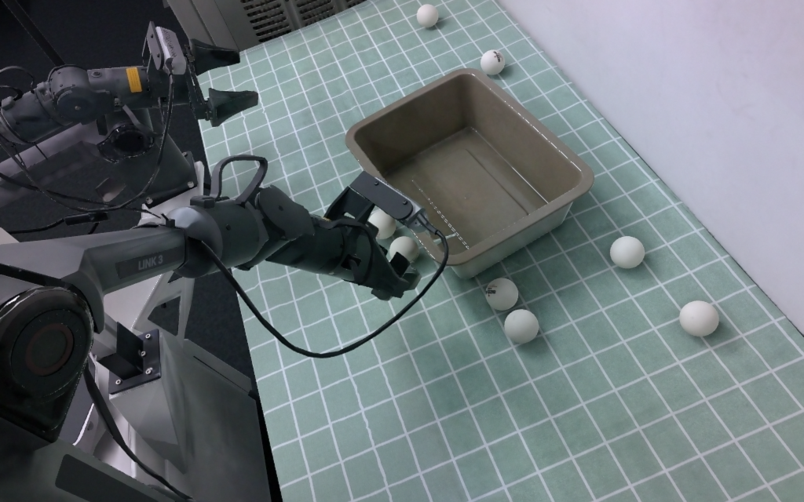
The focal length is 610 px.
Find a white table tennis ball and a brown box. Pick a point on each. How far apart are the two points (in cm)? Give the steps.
White table tennis ball: pixel (700, 318), depth ≈ 66.8 cm
Brown box: pixel (479, 151), depth ≈ 92.7 cm
Offset across the image ≈ 31.0 cm
Depth offset = 92.7 - 66.8 = 25.9 cm
Distance = √(offset across the image² + depth offset²) = √(31.0² + 25.9²) = 40.4 cm
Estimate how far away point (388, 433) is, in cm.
70.4
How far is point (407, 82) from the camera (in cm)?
105.9
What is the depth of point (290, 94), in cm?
110.9
